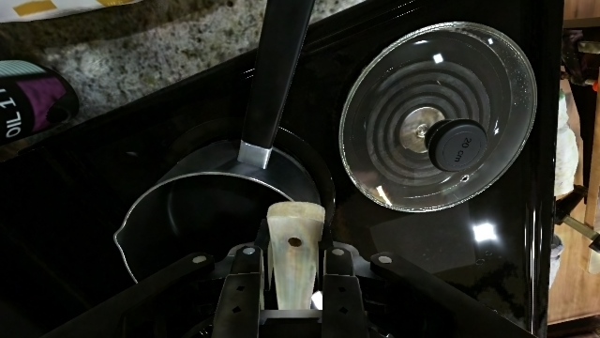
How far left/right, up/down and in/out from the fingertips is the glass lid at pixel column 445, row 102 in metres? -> 0.143 metres right, 0.083 metres up, 0.111 metres forward.
